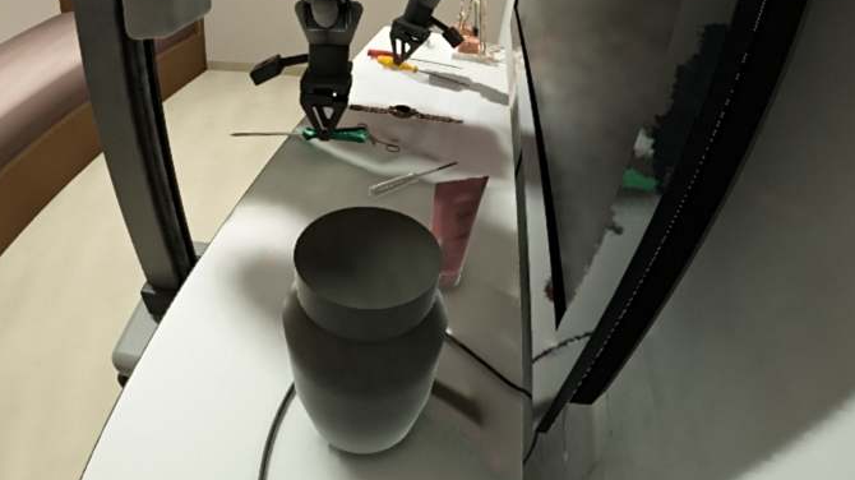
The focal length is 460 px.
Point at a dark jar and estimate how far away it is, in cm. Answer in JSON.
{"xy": [368, 298], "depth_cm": 22.2}
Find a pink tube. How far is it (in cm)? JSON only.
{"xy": [451, 234], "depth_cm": 43.1}
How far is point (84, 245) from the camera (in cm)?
137.5
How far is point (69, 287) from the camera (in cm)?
122.7
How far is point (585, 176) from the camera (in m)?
0.270
